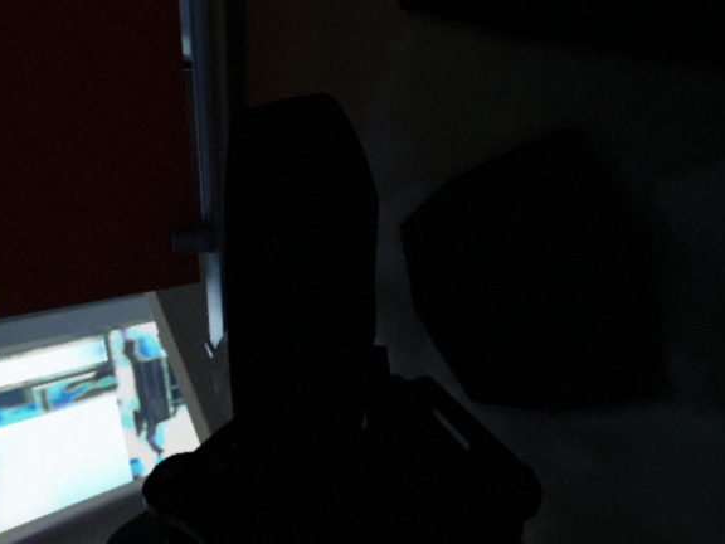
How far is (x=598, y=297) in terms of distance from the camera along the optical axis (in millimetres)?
242

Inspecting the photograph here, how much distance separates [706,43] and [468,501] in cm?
22.1

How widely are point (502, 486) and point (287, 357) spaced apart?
0.090 metres

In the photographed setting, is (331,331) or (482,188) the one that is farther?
(482,188)

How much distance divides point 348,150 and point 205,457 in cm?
9.5

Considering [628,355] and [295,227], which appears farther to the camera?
[628,355]

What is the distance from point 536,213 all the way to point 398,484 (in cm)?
21.6

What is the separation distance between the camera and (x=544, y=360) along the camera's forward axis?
11.03 inches

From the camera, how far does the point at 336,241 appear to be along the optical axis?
0.451 feet

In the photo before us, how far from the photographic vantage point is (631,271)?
0.746 ft

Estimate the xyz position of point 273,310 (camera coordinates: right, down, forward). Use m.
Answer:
(-0.033, 0.014, 0.157)

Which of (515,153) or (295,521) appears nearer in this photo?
(295,521)

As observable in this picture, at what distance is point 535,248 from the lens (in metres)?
0.271

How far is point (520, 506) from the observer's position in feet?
0.295

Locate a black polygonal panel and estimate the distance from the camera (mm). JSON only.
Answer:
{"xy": [563, 286], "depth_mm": 259}

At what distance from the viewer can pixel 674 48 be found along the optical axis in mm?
197

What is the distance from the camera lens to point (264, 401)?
0.429 feet

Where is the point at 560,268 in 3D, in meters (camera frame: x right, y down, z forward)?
(0.122, -0.002, 0.259)
